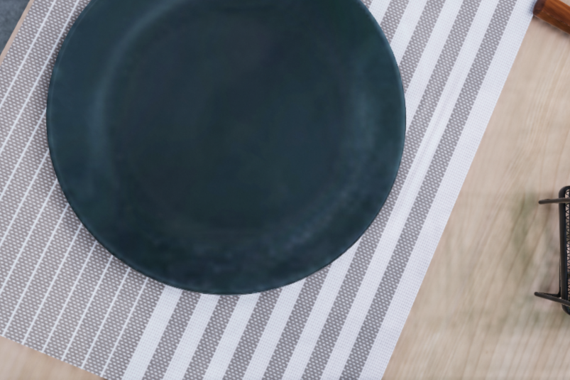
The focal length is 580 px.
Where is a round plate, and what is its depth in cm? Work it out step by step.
Pixel: (304, 140)
Opposite edges: (46, 133), (405, 133)
Size in the image = 405 - 46 = 359 px
Physical size ~ 21.1 cm
Depth = focal length * physical size / size in the image = 580 * 21.1 / 359 = 34.1 cm
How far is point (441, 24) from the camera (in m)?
0.39
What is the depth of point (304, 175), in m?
0.37
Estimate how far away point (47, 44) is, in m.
0.36
